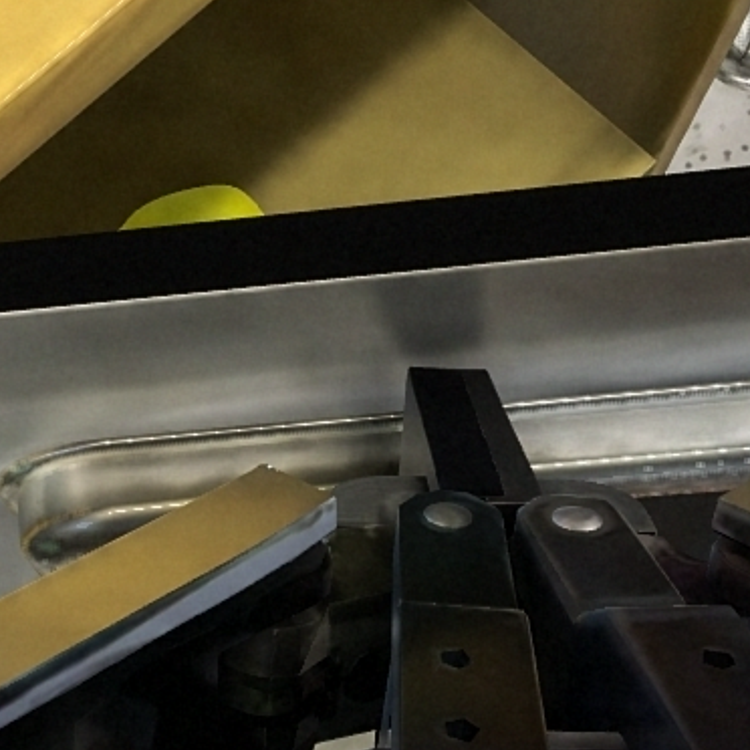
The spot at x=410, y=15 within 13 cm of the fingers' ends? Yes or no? no
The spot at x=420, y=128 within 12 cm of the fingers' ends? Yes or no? no
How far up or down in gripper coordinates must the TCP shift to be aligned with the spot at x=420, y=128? down: 3.2 cm
